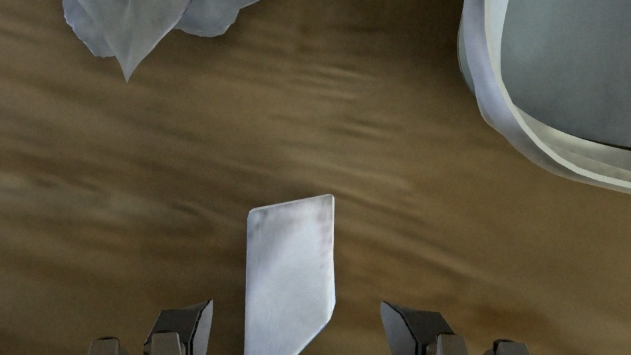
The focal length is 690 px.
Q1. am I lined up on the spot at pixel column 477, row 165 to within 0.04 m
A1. no

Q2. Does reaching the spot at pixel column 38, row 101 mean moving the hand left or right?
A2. left

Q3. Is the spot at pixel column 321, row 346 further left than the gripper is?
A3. no

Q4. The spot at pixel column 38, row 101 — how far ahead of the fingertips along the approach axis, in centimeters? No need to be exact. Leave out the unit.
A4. 11

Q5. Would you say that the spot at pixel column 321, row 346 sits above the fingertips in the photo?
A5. no

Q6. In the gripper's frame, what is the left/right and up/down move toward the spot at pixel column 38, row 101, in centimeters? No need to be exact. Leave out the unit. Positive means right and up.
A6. (-12, 7)

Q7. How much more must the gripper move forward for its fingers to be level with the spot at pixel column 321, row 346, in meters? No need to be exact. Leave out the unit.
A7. 0.09

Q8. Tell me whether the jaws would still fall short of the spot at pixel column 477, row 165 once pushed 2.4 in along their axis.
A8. yes

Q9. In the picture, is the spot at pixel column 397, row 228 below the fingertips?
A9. no

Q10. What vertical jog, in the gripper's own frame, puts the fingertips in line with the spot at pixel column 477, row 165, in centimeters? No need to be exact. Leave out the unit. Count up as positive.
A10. 4

